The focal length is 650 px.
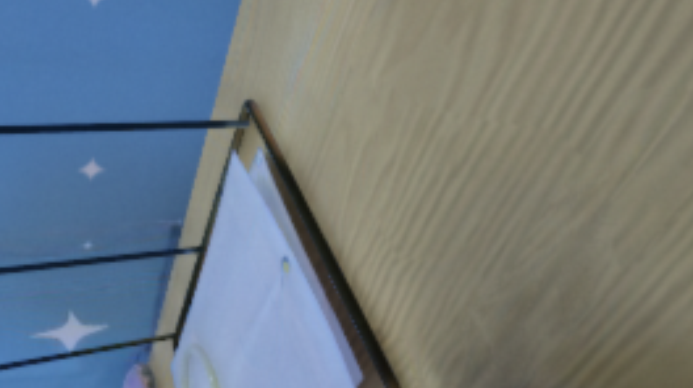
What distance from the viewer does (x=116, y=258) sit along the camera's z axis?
1.455 ft

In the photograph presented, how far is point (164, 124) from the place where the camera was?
0.38 metres

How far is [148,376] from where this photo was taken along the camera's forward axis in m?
0.62

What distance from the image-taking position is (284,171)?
1.179 feet
